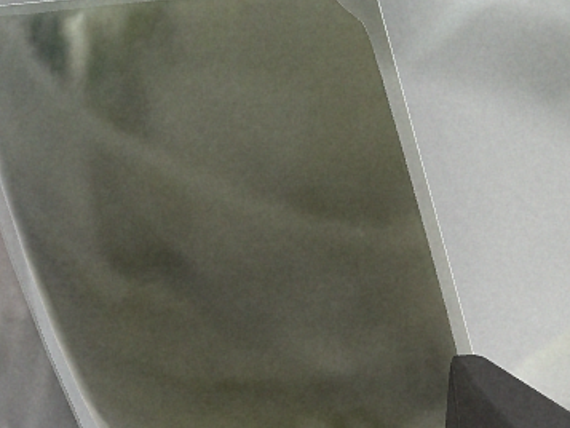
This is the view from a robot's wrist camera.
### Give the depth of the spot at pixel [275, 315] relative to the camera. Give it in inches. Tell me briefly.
The depth is 4.2 in.

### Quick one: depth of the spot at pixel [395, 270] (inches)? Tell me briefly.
Close to 4.1 in.

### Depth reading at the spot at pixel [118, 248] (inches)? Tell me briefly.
Depth: 4.2 in.

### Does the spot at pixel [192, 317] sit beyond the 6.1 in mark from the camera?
No

